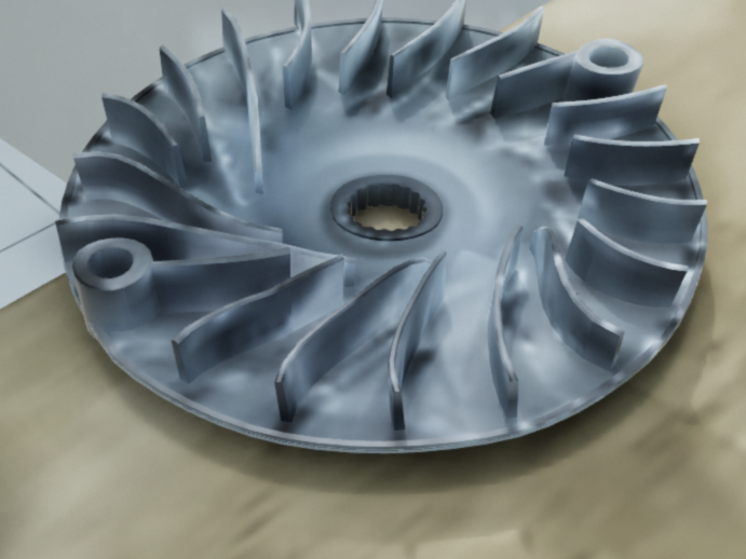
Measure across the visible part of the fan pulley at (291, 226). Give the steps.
Physical span ≈ 11.7 cm
Edges: (56, 226), (707, 226)
Apparent span = 707 − 56 = 651 px
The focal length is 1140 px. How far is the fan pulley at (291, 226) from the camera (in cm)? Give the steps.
Depth = focal length × physical span ÷ apparent span = 1140 × 11.7 ÷ 651 = 20.5 cm
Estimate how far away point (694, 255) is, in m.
0.209
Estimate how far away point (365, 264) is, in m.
0.214
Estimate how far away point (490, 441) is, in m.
0.178
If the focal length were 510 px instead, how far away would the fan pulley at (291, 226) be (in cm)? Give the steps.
Depth = focal length × physical span ÷ apparent span = 510 × 11.7 ÷ 651 = 9.2 cm
